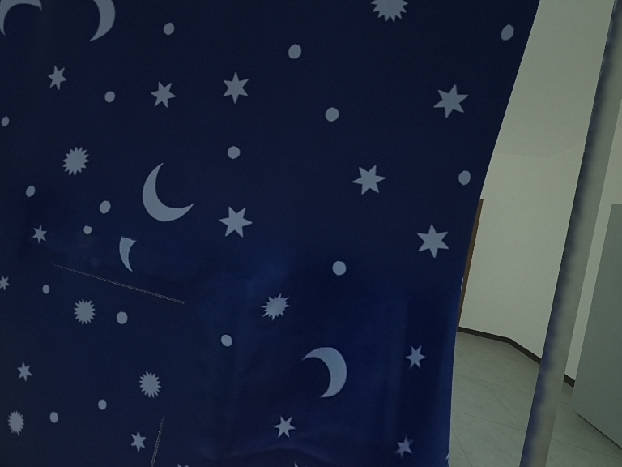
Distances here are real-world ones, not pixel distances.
| the point at <601, 86> to the point at <576, 252> dist | 189 millimeters |
| the point at <546, 417> ↔ the point at <541, 466> distance | 56 millimeters |
| measured distance the point at <605, 145> to the point at <603, 66> | 94 millimeters |
| the point at <576, 252> depth | 250 millimeters |
